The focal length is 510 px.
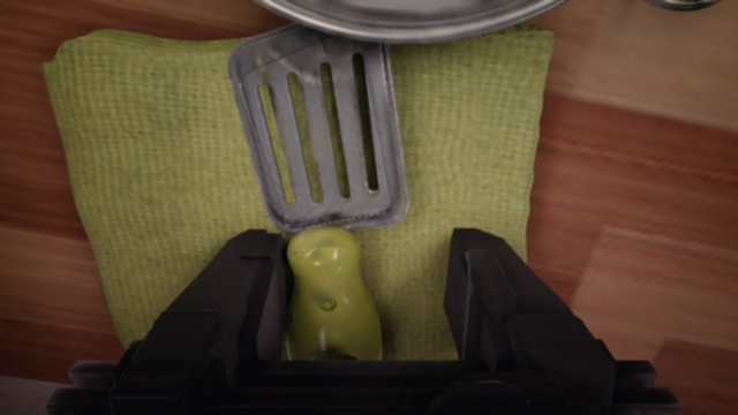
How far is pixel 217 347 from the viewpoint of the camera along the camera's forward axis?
0.265 feet

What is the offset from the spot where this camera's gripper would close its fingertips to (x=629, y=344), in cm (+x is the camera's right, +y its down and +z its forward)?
(7.4, 2.2, 1.9)

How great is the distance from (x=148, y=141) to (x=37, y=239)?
0.049 meters

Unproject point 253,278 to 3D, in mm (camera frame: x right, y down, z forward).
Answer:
(-23, 14, 102)

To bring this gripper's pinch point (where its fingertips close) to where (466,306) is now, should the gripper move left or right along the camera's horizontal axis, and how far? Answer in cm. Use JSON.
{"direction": "right", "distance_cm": 2.1}

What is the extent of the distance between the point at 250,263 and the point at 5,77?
0.070 meters

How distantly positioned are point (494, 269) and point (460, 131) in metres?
0.030

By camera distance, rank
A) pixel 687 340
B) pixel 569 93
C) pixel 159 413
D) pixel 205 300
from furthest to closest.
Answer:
pixel 687 340, pixel 569 93, pixel 205 300, pixel 159 413

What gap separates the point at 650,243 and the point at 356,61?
0.292ft

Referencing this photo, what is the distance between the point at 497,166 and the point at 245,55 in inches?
2.26

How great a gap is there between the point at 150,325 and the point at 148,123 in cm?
5.2

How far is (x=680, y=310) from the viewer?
0.140 metres

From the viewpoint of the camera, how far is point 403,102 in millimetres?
106

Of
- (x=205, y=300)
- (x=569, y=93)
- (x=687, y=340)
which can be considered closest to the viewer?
(x=205, y=300)

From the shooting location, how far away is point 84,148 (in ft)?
0.363

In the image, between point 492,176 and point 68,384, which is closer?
point 492,176

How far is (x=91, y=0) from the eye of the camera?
0.354ft

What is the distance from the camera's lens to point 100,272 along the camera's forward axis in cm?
12.4

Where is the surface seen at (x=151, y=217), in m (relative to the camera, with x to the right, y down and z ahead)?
(-0.049, 0.002, 0.116)

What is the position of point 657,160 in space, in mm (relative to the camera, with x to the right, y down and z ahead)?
(69, -11, 122)

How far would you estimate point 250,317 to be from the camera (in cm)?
9.2

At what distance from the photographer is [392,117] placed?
0.332ft

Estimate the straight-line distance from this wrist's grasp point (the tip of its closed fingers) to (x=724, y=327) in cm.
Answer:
10.3

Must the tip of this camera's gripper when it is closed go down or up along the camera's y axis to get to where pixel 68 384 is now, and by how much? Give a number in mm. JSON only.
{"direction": "down", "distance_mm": 35}

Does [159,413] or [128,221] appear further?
[128,221]

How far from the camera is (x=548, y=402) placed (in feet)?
0.232
